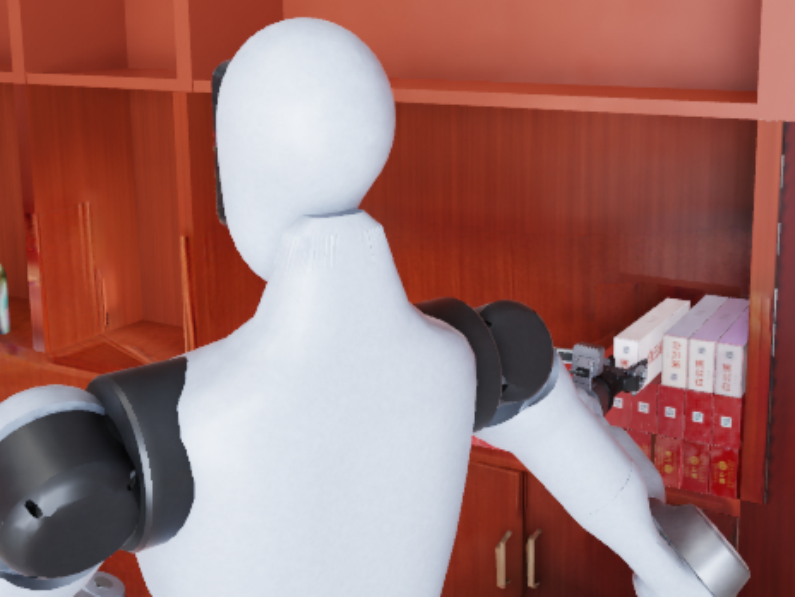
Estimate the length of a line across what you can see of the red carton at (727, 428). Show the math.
True size: about 9.0 cm
Edges: (726, 447), (729, 396)
Apparent size = sqrt((729 - 726)^2 + (447 - 396)^2) = 51 px
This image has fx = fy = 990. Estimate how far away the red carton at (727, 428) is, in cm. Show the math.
Depth = focal length * true size / apparent size = 990 * 9.0 / 51 = 174.7 cm
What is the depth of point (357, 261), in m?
0.784
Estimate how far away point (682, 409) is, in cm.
169.9
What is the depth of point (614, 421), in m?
1.759
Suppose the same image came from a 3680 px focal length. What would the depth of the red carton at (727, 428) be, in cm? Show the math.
Depth = focal length * true size / apparent size = 3680 * 9.0 / 51 = 649.4 cm
